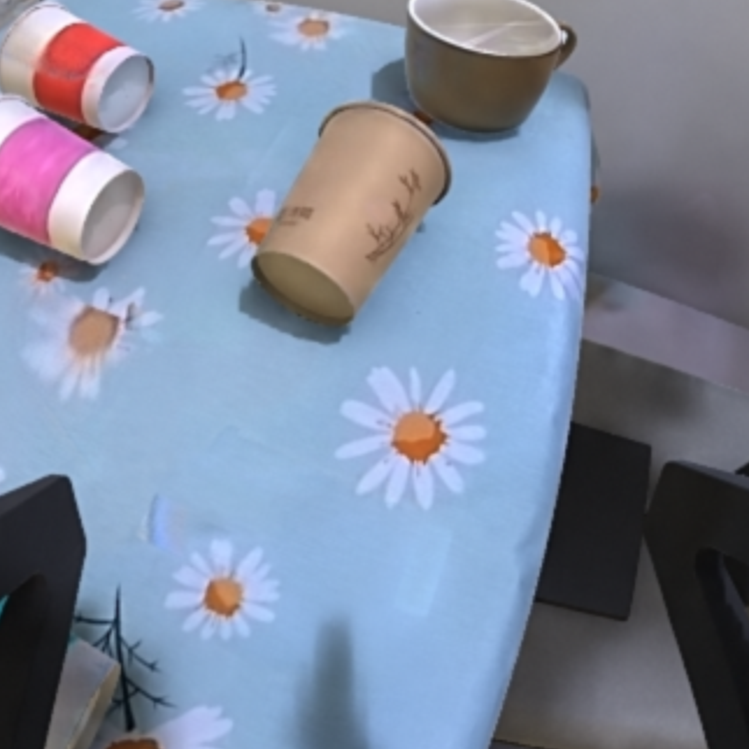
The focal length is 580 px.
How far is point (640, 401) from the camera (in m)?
0.591
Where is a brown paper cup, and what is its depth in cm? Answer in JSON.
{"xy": [338, 257], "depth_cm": 23.8}
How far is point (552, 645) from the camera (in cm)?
44.3
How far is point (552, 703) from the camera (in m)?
0.409
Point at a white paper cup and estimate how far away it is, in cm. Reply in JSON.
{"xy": [110, 96], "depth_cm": 33.9}
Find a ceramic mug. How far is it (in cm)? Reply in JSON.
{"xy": [480, 84], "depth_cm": 32.2}
